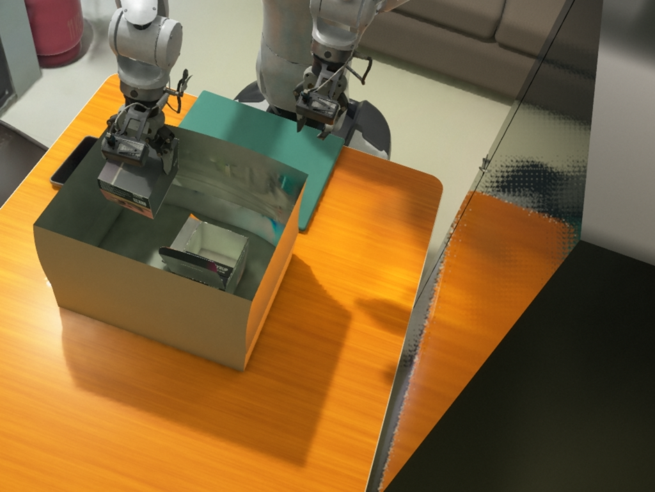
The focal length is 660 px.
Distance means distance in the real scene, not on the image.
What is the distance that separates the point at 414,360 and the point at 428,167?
5.419 feet

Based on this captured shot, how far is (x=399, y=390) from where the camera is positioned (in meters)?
1.326

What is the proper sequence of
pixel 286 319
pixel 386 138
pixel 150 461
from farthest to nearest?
pixel 386 138 > pixel 286 319 > pixel 150 461

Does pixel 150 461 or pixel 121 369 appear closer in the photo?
pixel 150 461

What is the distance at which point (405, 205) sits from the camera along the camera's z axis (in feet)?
5.311

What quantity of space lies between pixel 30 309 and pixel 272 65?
0.817 m

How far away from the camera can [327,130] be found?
1200 mm

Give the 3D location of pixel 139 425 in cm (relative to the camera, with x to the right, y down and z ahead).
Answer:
(-34.3, 32.6, 120.3)

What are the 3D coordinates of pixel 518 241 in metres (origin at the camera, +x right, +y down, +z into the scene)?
(0.219, -0.006, 0.757)

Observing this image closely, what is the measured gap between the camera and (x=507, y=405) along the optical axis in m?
0.764

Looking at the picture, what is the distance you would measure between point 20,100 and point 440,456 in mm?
2392

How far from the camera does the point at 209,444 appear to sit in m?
1.203

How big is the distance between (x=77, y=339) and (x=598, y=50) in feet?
3.418

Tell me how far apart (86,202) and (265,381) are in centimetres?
49.8

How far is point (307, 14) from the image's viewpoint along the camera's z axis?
1.500 metres

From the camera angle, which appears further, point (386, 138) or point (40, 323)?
point (386, 138)

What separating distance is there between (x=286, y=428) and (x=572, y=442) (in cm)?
60.0

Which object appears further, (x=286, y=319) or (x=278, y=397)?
(x=286, y=319)

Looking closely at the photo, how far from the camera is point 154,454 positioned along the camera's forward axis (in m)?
1.177

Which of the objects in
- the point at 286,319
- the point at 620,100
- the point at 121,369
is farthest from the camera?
the point at 286,319

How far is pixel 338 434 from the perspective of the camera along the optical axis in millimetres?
1253

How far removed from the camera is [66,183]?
3.832 feet

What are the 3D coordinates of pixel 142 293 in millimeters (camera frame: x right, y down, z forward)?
(-328, 83, 1169)
